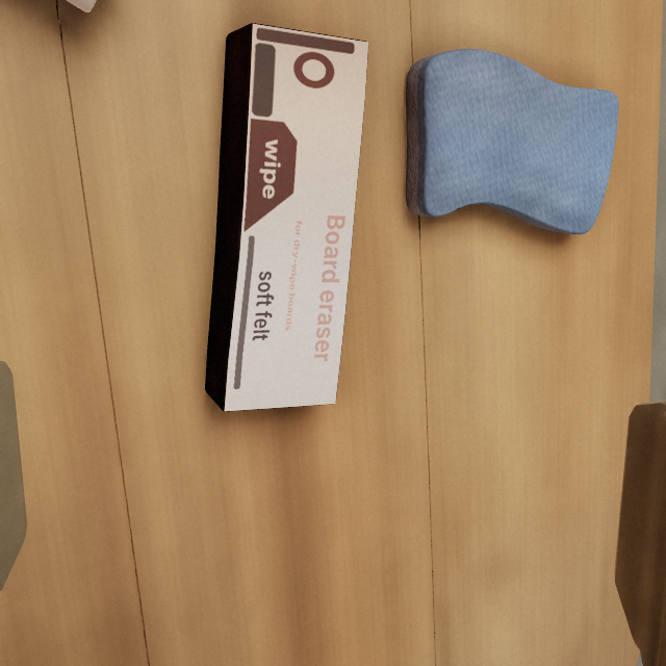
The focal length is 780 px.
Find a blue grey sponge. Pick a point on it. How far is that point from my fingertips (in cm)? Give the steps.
Where the fingertips would meet: at (332, 463), depth ~ 12.0 cm
Blue grey sponge: at (519, 162), depth ~ 36.6 cm
Ahead = object depth - fingertip depth = 36.6 - 12.0 = 24.6 cm
Right of the fingertips ~ 8.8 cm
Down from the fingertips ~ -10.0 cm
Total distance = sqrt(ahead**2 + right**2 + down**2) = sqrt(24.6**2 + 8.8**2 + (-10.0)**2) = 28.0 cm
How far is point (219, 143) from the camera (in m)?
0.330
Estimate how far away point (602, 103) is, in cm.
37.7
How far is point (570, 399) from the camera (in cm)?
43.5
